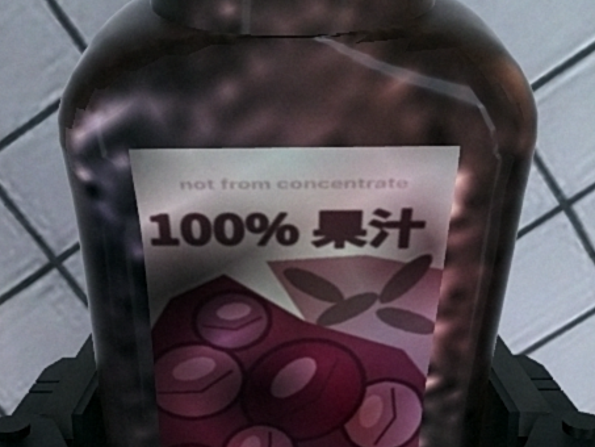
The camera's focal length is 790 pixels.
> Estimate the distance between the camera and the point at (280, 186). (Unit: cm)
10.1 cm
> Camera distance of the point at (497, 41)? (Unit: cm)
10.2 cm
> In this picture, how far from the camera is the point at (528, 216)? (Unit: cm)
25.2 cm
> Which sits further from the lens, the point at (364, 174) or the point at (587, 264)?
The point at (587, 264)
